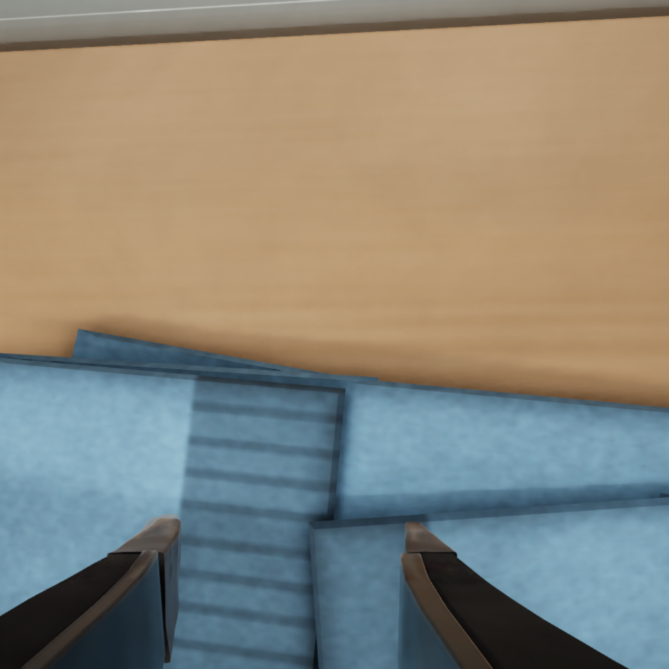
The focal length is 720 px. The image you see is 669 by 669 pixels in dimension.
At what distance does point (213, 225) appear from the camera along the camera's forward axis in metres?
0.180

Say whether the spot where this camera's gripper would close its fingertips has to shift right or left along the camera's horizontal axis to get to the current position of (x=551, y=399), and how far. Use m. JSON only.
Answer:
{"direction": "right", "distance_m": 0.053}

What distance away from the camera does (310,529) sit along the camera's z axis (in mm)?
147

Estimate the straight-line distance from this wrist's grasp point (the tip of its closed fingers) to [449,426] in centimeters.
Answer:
6.2

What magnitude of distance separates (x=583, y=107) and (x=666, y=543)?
0.100 meters

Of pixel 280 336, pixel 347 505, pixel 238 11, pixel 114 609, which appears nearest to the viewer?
pixel 114 609

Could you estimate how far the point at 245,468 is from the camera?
153mm

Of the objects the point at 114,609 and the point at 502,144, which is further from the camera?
the point at 502,144

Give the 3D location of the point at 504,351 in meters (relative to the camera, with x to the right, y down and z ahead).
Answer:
(0.040, 0.004, 0.167)

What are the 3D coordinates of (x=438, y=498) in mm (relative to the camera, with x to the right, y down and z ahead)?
(22, 35, 152)

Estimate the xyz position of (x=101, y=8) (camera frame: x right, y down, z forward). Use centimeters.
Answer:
(-6.6, -9.2, 20.3)

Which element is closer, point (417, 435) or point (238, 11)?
point (417, 435)

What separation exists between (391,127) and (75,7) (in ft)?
0.329

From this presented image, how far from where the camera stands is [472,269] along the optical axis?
0.170m

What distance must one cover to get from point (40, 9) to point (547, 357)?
0.557ft

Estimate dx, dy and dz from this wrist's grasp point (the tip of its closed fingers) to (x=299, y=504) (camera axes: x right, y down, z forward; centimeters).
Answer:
(-0.1, 0.5, 5.0)

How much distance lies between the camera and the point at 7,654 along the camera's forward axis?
0.064m

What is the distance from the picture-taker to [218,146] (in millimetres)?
183

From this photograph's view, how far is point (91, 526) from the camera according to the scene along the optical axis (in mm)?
156

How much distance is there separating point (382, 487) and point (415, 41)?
0.109m

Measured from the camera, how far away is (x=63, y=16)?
8.06 inches

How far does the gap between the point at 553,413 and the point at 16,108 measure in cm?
15.7

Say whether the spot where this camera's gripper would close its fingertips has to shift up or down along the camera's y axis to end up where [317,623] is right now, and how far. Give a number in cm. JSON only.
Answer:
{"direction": "down", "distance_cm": 2.8}

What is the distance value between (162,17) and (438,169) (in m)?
0.093

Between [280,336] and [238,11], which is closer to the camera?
[280,336]

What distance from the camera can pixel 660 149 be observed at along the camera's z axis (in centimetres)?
16.8

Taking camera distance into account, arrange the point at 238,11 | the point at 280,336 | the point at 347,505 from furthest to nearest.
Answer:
the point at 238,11, the point at 280,336, the point at 347,505
